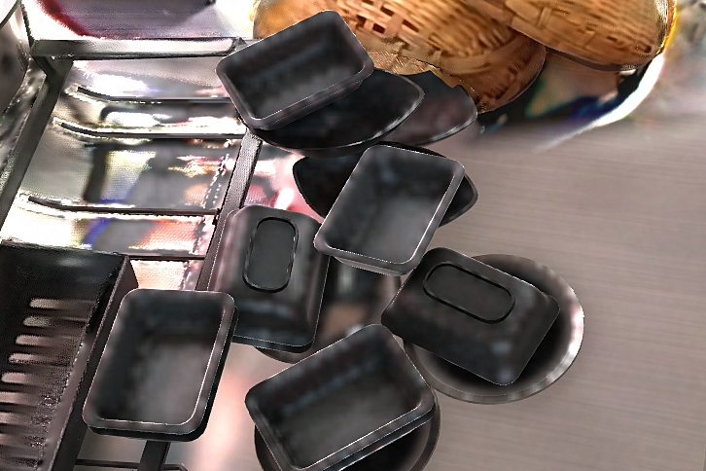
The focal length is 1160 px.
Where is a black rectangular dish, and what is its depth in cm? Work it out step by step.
Location: (333, 66)
Endpoints: (232, 101), (358, 40)
Apparent span = √((358 - 232)² + (101 - 40)²) = 140 px
Physical span ≈ 9.2 cm
Depth = focal length · physical span / apparent span = 1160 · 9.2 / 140 = 76.2 cm
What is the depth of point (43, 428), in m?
0.69
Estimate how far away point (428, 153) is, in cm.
76.3
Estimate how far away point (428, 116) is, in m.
0.81
